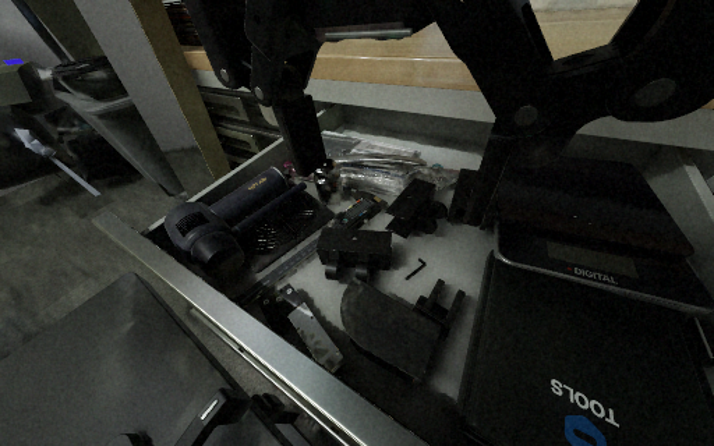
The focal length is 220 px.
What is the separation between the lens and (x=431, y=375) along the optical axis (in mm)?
183

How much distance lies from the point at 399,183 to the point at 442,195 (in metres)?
0.07

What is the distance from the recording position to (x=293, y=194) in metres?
0.31

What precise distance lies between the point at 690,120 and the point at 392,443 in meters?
0.38

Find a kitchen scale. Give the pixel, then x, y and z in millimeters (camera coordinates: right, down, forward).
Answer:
(561, 223), at (205, 1, 226)

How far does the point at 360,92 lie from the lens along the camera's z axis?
366mm

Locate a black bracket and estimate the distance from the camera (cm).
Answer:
(363, 257), 23.3 cm

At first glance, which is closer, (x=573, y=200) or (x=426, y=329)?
(x=426, y=329)

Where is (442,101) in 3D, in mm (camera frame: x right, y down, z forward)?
(119, -170, 312)

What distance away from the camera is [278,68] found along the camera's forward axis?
0.09m

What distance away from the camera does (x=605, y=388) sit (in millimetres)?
146

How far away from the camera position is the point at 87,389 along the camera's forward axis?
0.805 ft

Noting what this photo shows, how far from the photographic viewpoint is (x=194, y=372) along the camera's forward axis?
0.25 metres

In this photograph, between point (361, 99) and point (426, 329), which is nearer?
point (426, 329)

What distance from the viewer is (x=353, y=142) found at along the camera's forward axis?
40.0cm

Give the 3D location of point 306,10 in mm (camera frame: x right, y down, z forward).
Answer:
(-15, -64, 68)

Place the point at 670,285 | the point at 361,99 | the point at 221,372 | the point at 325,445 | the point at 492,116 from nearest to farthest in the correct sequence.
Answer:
the point at 670,285 < the point at 221,372 < the point at 492,116 < the point at 361,99 < the point at 325,445

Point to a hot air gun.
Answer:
(216, 250)

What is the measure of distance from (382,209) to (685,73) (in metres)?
0.28

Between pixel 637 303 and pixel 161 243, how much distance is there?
1.555 ft
